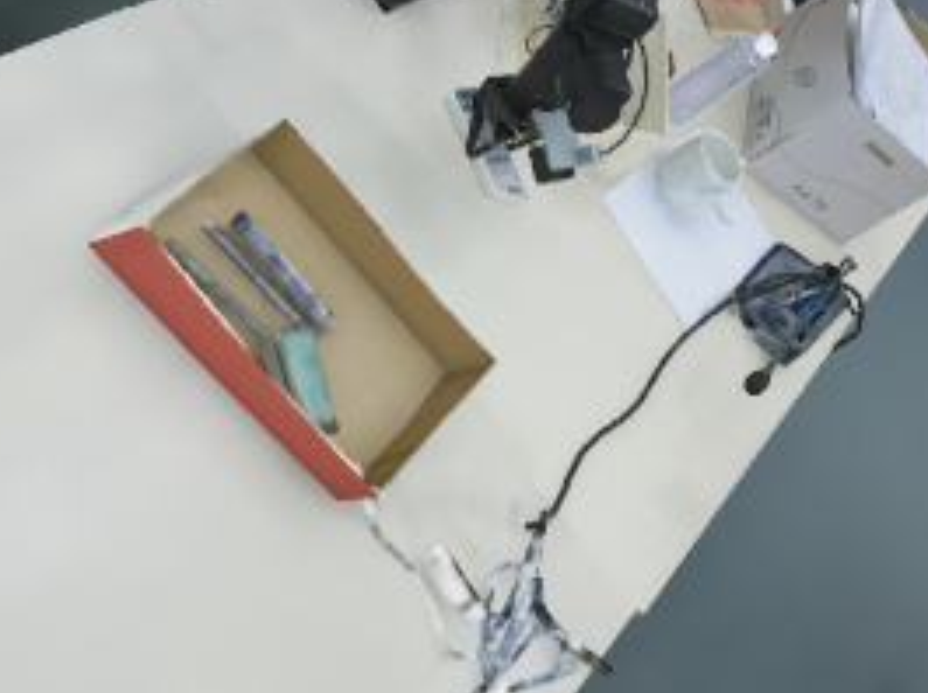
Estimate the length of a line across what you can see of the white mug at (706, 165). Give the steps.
Real size ≈ 12.5 cm
Endpoints: (662, 196), (735, 147)
Size in pixels = √((735 − 662)² + (196 − 147)²) = 88 px
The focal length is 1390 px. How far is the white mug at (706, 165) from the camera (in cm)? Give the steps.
Depth = focal length × real size ÷ size in pixels = 1390 × 12.5 ÷ 88 = 197.4 cm
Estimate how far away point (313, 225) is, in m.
1.468
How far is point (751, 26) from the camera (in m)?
2.302
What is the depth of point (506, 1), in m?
1.864
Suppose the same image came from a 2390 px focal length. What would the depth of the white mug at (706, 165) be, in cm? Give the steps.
Depth = focal length × real size ÷ size in pixels = 2390 × 12.5 ÷ 88 = 339.5 cm
